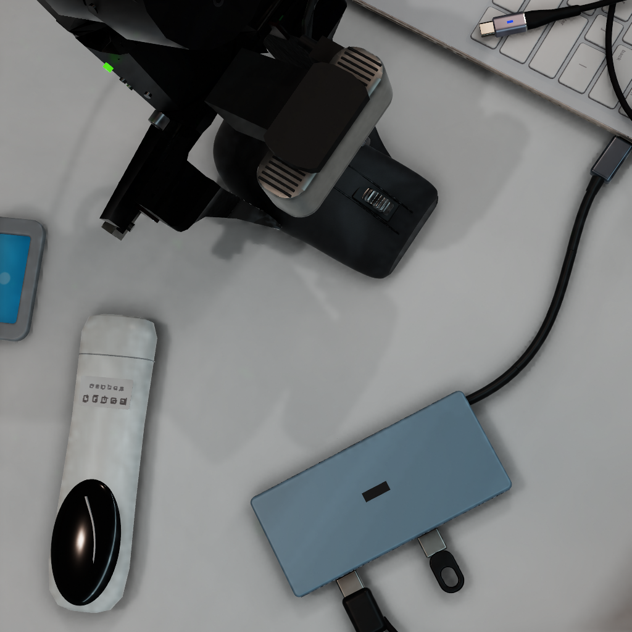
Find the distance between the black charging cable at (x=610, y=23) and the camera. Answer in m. 0.61 meters
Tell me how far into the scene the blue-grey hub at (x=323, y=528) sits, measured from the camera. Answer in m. 0.58 meters
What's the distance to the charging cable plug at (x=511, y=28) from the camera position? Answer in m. 0.62 meters
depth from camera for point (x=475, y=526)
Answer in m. 0.59 meters
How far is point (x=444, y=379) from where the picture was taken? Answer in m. 0.61 meters
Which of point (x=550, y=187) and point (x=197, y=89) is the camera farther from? Point (x=550, y=187)
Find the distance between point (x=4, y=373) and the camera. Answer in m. 0.64 meters
